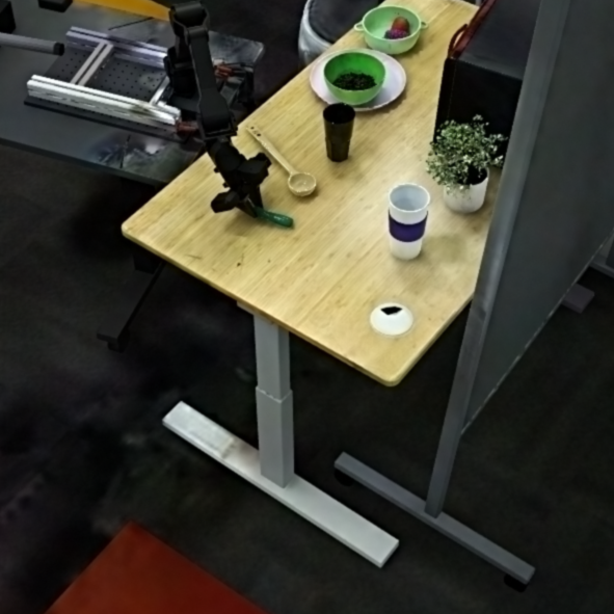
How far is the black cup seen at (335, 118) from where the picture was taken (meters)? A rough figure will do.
2.9
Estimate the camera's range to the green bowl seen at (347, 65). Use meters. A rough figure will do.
3.1
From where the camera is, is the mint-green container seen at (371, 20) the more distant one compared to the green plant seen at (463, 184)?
yes
